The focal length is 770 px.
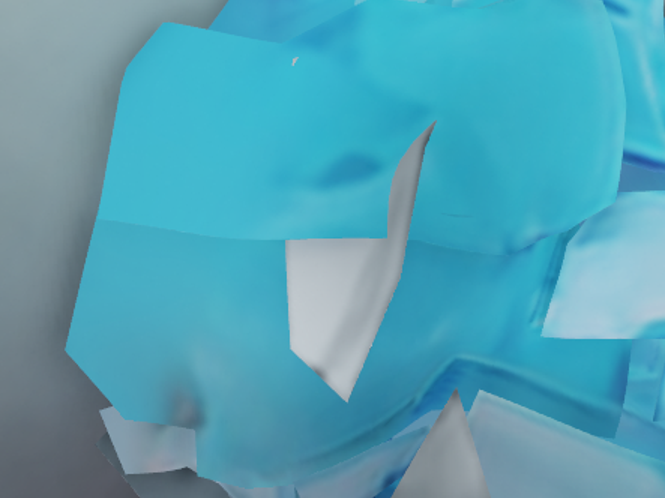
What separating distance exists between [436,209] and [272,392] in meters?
0.060

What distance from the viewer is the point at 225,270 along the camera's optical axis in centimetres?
17.6

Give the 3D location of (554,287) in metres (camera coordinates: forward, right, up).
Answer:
(0.154, 0.046, -0.008)

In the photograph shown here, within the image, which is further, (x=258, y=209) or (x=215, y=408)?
(x=215, y=408)

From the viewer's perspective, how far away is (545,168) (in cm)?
14.6

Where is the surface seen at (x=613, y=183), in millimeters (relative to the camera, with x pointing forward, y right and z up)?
(140, 53, 12)

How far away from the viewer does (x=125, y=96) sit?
186 mm

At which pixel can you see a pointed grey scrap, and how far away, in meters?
(349, 315), 0.138 meters

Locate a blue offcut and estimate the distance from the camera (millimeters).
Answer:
(538, 95), 148 millimeters

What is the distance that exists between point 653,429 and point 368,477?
2.59 inches

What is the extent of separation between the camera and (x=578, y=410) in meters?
0.154

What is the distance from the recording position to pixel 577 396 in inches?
6.09

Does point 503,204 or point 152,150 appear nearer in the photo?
point 503,204

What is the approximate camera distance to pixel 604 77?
0.145 meters

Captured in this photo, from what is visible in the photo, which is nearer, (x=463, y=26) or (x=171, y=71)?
(x=463, y=26)

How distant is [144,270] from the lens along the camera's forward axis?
0.196 meters

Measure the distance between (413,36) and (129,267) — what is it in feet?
0.302

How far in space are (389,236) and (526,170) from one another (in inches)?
1.19

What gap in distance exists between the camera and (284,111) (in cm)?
16.0
